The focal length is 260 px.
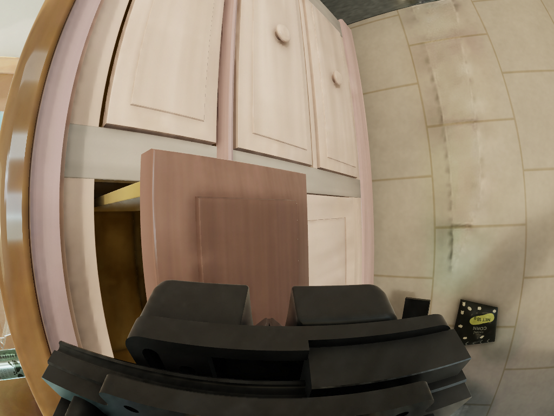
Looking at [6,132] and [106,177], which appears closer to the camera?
[6,132]

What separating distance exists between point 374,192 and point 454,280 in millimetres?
397

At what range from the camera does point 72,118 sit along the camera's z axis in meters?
0.19

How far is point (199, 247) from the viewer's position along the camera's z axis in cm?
14.3

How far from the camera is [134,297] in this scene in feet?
1.54

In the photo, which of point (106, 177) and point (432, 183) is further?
point (432, 183)

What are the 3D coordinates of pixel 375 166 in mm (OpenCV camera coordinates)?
(331, -139, 822)

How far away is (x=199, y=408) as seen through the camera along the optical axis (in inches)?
1.00

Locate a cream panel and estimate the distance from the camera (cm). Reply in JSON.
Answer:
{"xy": [323, 44], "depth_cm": 60.4}

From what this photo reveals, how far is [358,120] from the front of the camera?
30.11 inches

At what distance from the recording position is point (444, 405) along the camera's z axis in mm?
28

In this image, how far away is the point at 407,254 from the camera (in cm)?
75.3

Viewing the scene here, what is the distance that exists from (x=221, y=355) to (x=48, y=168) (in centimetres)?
22.5

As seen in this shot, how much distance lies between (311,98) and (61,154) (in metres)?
0.51

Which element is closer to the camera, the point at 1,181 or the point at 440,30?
the point at 1,181

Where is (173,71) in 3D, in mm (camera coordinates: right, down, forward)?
(-126, -167, 271)

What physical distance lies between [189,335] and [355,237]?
28.05 inches

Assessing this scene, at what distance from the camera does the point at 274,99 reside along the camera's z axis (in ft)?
1.39
